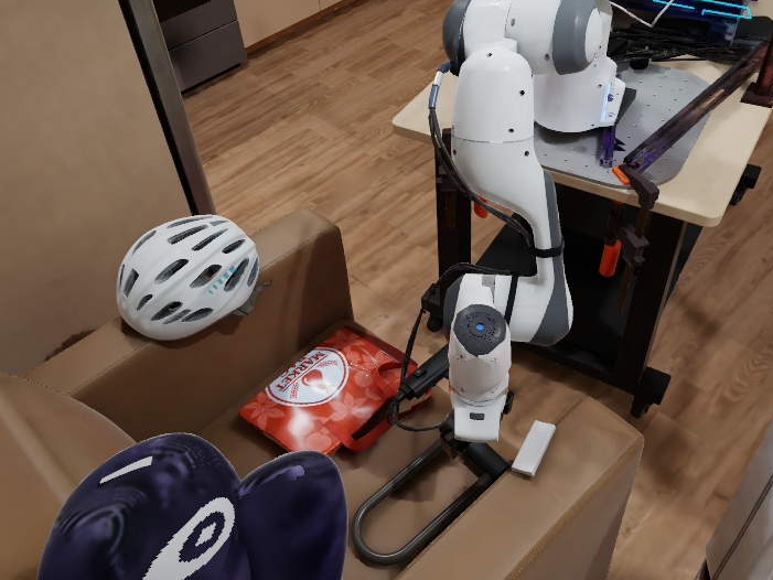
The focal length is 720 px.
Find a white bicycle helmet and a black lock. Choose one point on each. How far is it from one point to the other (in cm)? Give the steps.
White bicycle helmet: at (167, 246), depth ≈ 117.3 cm
Black lock: at (480, 453), depth ≈ 120.0 cm
Offset in the image plane ≈ 62.1 cm
Depth offset = 120.0 - 117.3 = 2.7 cm
Total distance = sqrt(offset in the image plane^2 + depth offset^2) = sqrt(62.1^2 + 2.7^2) = 62.2 cm
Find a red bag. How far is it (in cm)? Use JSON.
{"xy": [328, 404], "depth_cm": 129.7}
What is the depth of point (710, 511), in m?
1.610
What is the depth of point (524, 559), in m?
0.883
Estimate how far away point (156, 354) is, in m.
1.203
